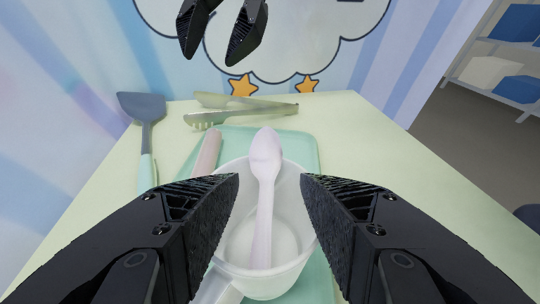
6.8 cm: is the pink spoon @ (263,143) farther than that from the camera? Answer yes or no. Yes
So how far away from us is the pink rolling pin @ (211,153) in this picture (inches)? Approximately 11.2 in
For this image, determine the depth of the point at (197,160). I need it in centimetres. Approximately 26.9 cm
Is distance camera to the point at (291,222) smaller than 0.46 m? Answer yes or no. Yes
